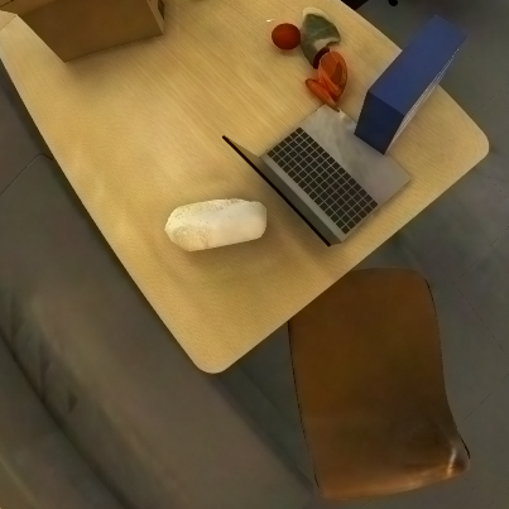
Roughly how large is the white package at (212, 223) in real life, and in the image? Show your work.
True size ≈ 20.9 cm
Opposite edges: (165, 231), (266, 215)
Size in the image = √((266 − 165)² + (231 − 215)²) = 102 px
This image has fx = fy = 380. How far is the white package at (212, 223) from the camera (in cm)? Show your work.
Depth = focal length × true size ÷ size in the image = 380 × 20.9 ÷ 102 = 77.9 cm
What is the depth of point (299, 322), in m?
1.057
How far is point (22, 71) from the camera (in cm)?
89.1
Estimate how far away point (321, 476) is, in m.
0.832
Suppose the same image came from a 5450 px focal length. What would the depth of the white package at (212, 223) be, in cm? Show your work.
Depth = focal length × true size ÷ size in the image = 5450 × 20.9 ÷ 102 = 1116.7 cm
